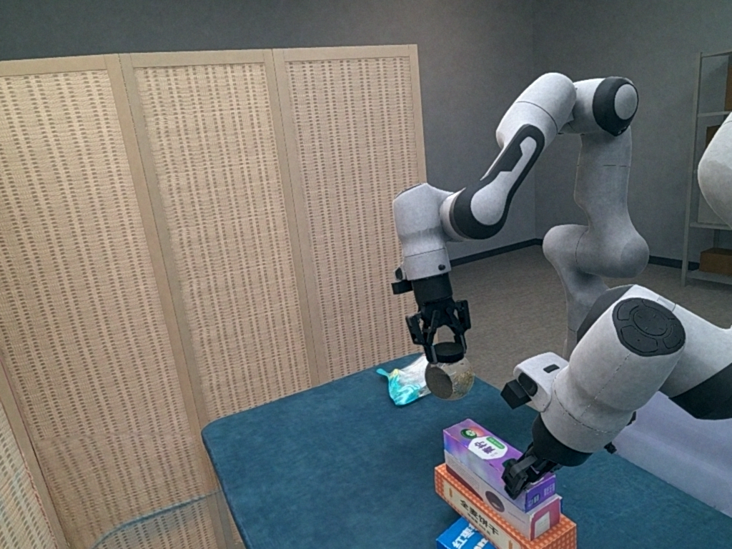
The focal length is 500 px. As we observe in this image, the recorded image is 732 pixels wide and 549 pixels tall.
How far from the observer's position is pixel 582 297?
3.849 ft

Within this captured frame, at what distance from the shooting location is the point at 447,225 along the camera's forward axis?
3.091ft

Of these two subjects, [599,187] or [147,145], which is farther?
[147,145]

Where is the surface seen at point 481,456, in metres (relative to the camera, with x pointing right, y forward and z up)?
(0.175, 0.753, -0.276)

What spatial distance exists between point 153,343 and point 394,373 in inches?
30.15

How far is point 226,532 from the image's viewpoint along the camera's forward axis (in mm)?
1779

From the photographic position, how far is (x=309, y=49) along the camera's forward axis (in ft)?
5.120

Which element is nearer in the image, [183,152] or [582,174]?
[582,174]

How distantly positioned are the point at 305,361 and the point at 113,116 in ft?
3.201

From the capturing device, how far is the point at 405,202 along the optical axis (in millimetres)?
939

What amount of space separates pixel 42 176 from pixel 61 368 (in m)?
0.551

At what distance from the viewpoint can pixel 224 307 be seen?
1616mm

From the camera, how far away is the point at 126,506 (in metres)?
1.578

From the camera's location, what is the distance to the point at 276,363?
1730mm

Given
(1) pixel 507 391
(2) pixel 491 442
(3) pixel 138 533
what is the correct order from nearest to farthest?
(1) pixel 507 391 → (2) pixel 491 442 → (3) pixel 138 533

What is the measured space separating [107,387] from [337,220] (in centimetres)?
88.9

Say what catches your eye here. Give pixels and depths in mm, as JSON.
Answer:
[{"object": "clear jar", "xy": [450, 382], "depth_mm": 949}, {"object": "orange biscuit box", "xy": [456, 499], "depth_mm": 819}]

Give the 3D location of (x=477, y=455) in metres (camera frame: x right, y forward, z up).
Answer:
(0.170, 0.758, -0.277)
